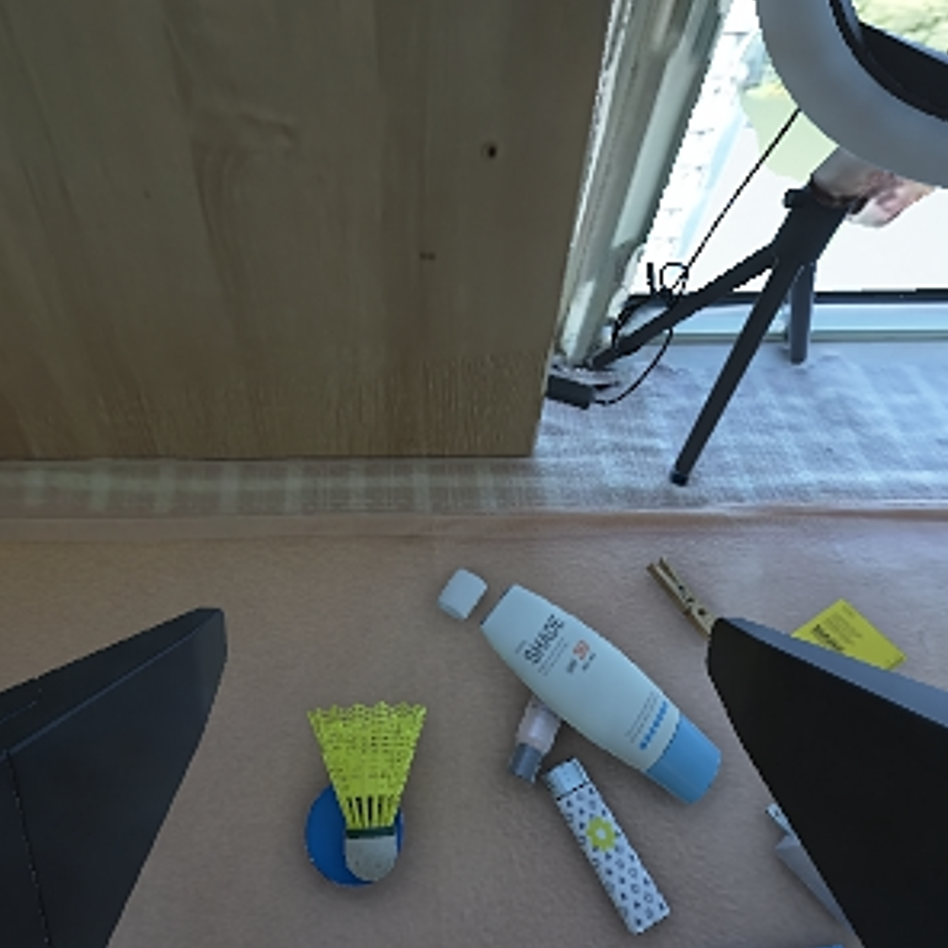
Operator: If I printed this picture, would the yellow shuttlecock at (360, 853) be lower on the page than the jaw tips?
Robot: Yes
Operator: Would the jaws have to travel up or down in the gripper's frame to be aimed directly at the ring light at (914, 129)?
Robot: up
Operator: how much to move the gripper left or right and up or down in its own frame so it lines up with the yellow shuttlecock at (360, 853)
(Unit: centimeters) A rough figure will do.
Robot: left by 3 and down by 20
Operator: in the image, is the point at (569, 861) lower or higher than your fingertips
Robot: Lower
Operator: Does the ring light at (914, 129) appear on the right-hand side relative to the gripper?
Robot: Yes
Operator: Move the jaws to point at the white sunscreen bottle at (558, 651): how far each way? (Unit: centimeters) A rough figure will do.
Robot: right by 8 and down by 13
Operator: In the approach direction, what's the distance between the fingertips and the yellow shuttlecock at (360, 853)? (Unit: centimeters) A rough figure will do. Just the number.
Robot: 14
